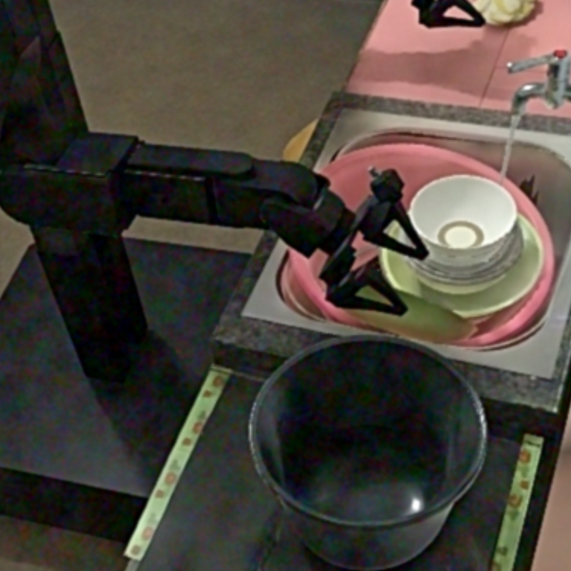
Give me the range from the camera to pixel x=22, y=477. [m] Digits only.
Answer: 1.83
What depth does the camera see pixel x=416, y=337 at in m? Digits only.
Answer: 1.28
Need depth of the white bowl at x=474, y=210 from the camera. [m] Digits only.
Answer: 1.41
